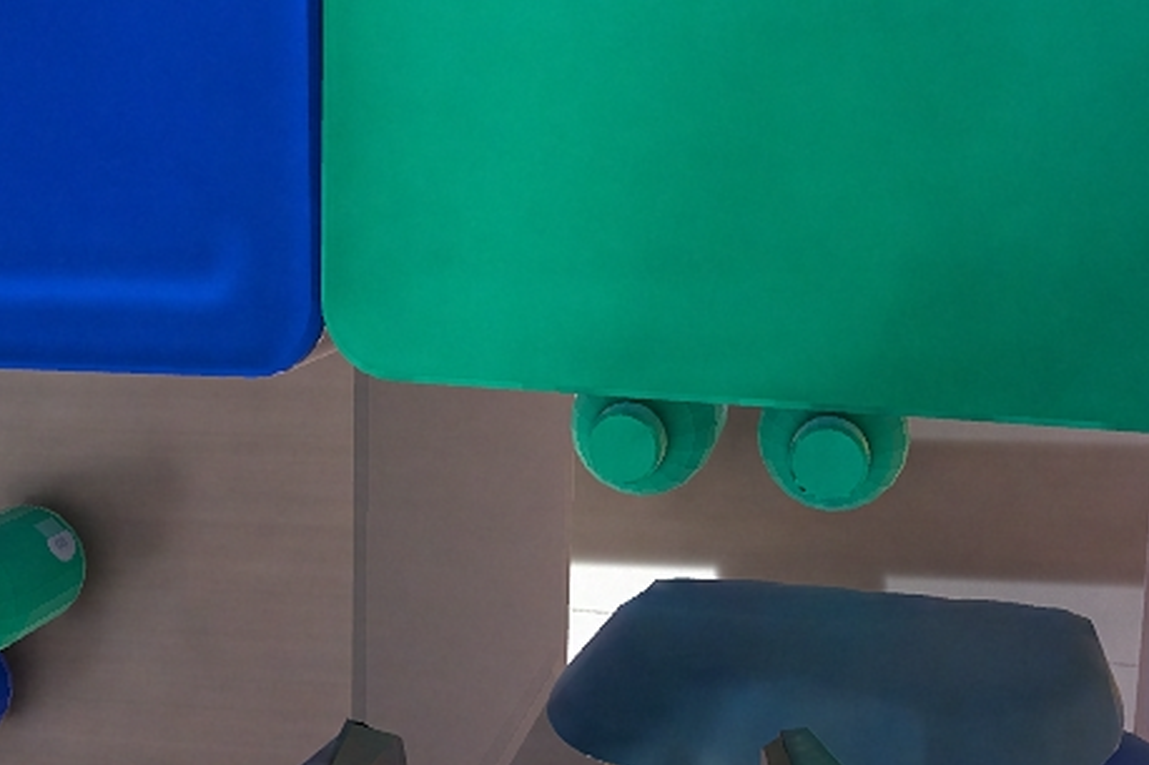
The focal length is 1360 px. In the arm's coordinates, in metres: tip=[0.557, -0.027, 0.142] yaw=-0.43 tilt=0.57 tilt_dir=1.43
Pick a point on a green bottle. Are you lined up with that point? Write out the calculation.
Green bottle: at (23, 588)
Spot straight below the gripper: (740, 399)
Offset right in the picture ≈ -0.144 m
Offset up in the picture ≈ -0.041 m
Picture right, in the arm's axes = (cos(yaw), sin(yaw)) = (cos(-0.43), sin(-0.43)) = (0.909, -0.417)
Picture up, in the arm's axes = (-sin(yaw), cos(yaw)) = (0.417, 0.909)
Move = offset right × picture right + offset up × picture up = -0.144 × (0.909, -0.417) + (-0.041) × (0.417, 0.909) = (-0.148, 0.023) m
Goal = tip + move = (0.557, -0.027) + (-0.148, 0.023) = (0.409, -0.004) m
Length of the move = √((-0.148)² + 0.023²) = 0.150 m
Lined up (within 0.02 m)? 0.150 ≥ 0.02, so no
